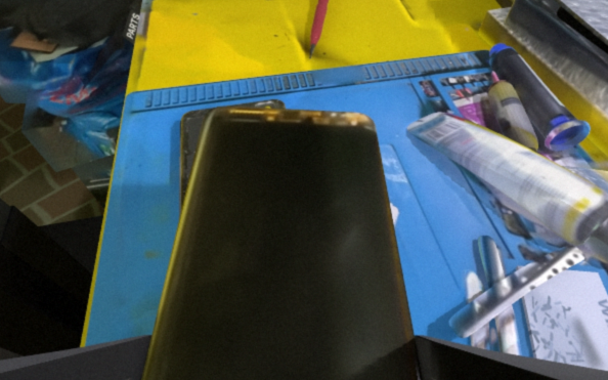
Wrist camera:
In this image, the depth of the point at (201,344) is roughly 110 millimetres.
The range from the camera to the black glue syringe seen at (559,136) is 245 millimetres.
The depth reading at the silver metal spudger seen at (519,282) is 189 millimetres.
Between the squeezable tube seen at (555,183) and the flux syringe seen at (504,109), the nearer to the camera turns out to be the squeezable tube.
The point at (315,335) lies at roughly 112 millimetres from the camera.
